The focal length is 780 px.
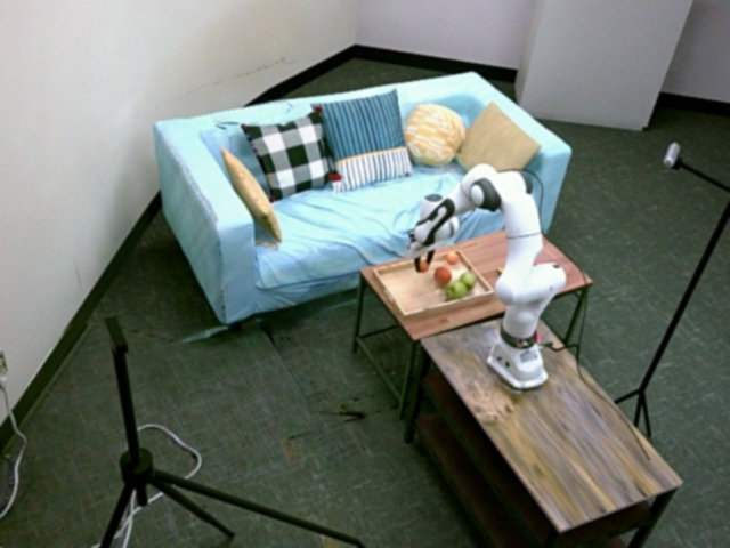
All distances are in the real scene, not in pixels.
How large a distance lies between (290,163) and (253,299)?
0.665m

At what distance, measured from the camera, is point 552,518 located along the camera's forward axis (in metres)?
2.265

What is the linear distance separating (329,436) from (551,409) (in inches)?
38.58

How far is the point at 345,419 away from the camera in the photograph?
127.65 inches

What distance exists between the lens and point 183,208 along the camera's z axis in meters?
3.406

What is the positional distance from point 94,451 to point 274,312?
3.460ft

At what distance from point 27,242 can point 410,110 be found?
1.995m

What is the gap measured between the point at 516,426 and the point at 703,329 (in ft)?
5.995

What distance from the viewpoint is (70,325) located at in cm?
337.1

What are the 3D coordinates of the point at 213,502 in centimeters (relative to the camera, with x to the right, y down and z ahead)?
(-56.2, 85.1, 288.6)

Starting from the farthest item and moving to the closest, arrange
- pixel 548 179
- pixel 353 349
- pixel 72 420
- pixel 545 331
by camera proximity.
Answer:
pixel 548 179 > pixel 353 349 > pixel 72 420 > pixel 545 331

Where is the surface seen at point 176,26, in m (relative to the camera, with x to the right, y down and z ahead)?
(-0.956, -1.251, 3.929)

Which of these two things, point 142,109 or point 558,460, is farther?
point 142,109

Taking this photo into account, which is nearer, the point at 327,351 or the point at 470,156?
the point at 327,351

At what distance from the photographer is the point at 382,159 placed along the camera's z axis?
3.729 metres

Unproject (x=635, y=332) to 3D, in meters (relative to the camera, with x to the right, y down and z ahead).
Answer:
(1.335, 0.290, 3.822)

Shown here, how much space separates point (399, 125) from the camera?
3.802 m

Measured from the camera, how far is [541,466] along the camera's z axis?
7.912 ft

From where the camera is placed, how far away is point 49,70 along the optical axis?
283.0 centimetres

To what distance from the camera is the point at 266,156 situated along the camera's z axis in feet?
11.549

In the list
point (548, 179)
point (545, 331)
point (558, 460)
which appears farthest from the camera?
point (548, 179)

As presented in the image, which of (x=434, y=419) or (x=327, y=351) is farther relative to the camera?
(x=327, y=351)

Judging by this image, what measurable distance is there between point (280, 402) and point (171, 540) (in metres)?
0.739
